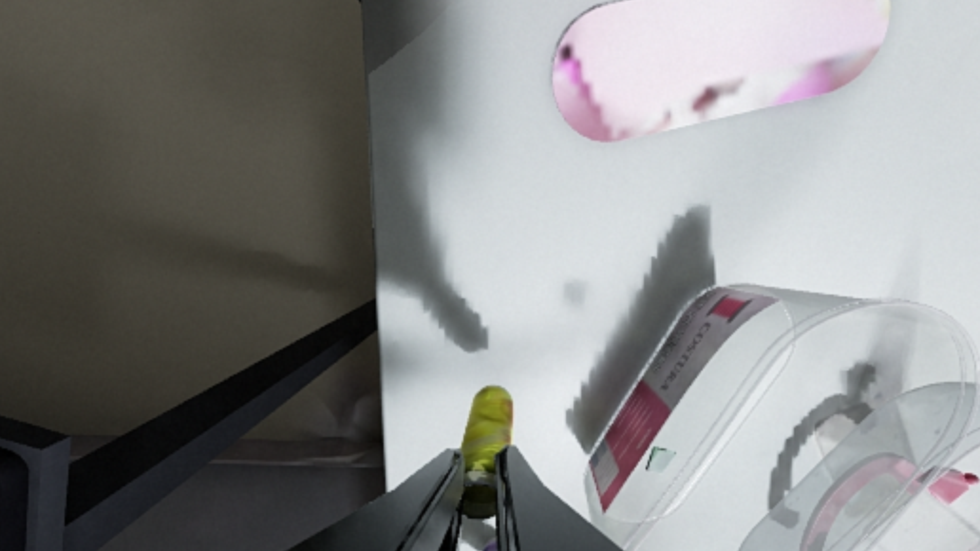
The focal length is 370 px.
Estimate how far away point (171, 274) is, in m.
0.957
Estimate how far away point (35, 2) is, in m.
0.813
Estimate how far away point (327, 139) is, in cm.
88.0
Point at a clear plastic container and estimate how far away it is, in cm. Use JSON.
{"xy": [800, 424], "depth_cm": 15.8}
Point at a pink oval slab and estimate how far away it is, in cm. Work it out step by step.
Location: (741, 21)
Opposite edges: (553, 87), (890, 7)
Apparent size = sqrt((890 - 553)^2 + (87 - 7)^2) = 346 px
True size: about 13.1 cm
Depth = focal length * true size / apparent size = 370 * 13.1 / 346 = 14.0 cm
